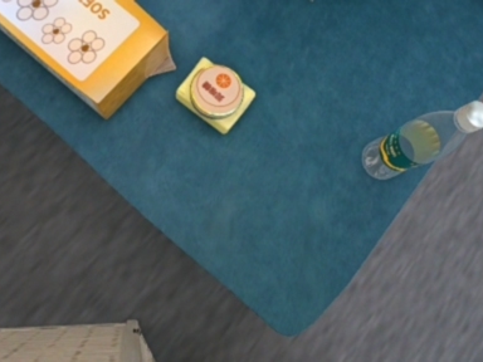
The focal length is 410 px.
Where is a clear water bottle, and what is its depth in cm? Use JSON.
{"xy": [437, 141], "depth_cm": 48.9}
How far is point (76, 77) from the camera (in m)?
0.514
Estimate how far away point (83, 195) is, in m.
1.261
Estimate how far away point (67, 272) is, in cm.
121.2
